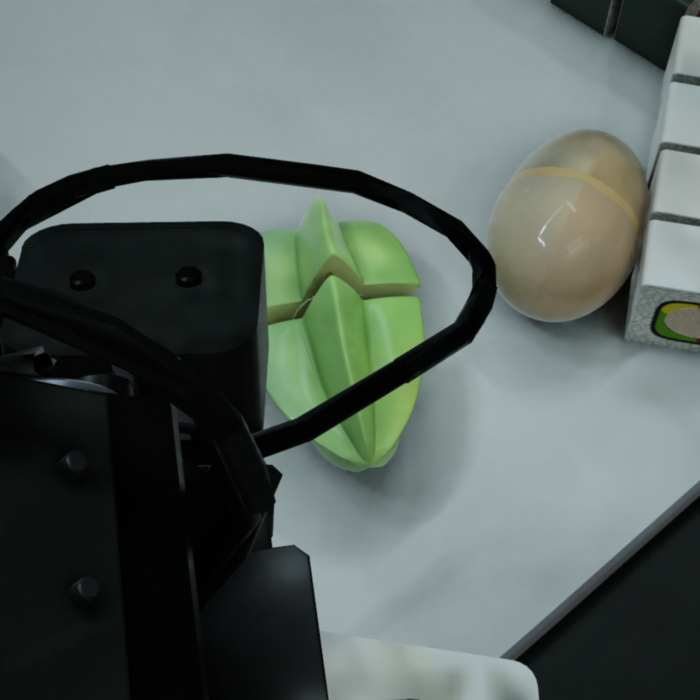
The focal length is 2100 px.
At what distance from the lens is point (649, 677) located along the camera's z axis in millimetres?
575

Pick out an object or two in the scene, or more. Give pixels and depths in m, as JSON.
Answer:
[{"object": "beige ovoid toy", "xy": [557, 271], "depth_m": 0.576}, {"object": "toy egg", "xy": [625, 180], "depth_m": 0.590}]

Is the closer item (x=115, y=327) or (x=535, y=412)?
(x=115, y=327)

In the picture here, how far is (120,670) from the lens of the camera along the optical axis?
0.250m

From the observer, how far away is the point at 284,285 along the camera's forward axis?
0.579 meters

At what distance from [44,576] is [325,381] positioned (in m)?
0.317

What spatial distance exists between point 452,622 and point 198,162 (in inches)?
7.05

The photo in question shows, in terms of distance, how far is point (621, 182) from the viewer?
1.930ft

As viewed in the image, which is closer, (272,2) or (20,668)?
(20,668)

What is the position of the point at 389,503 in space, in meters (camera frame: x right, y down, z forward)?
(0.011, 0.043, 0.586)

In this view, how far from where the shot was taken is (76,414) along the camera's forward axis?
262mm

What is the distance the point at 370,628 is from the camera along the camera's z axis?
570 mm

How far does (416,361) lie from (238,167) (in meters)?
0.066

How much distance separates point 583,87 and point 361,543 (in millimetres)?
165

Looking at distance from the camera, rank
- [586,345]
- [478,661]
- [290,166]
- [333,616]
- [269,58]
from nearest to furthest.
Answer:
[478,661] < [290,166] < [333,616] < [586,345] < [269,58]

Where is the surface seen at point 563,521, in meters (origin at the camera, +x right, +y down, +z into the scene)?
(0.060, 0.048, 0.585)

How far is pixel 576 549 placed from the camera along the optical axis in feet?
1.908

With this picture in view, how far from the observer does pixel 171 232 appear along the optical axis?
0.410 metres
